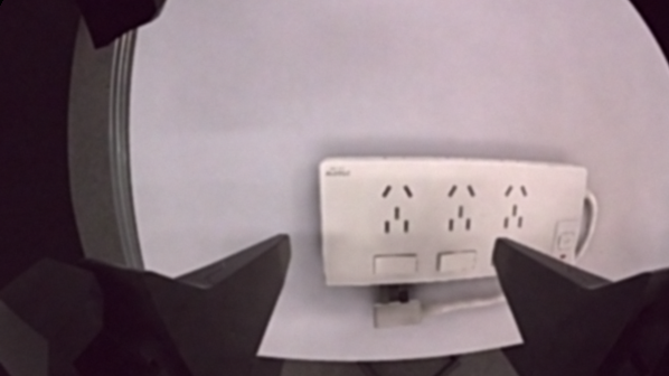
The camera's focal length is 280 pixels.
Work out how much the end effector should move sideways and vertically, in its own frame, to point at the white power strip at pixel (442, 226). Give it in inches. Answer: Right by 1.5in, down by 0.8in.
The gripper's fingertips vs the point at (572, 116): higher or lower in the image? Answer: Lower.
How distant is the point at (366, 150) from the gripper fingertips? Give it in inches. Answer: About 3.9in.
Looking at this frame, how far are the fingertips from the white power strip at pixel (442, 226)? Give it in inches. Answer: About 3.1in.
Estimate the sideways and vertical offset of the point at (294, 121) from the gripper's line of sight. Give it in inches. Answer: Left by 2.5in, up by 1.8in.
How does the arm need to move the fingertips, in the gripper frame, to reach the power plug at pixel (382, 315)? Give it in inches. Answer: Left by 0.0in, down by 3.1in, forward by 1.9in.
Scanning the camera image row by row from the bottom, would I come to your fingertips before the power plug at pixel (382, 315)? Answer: No.
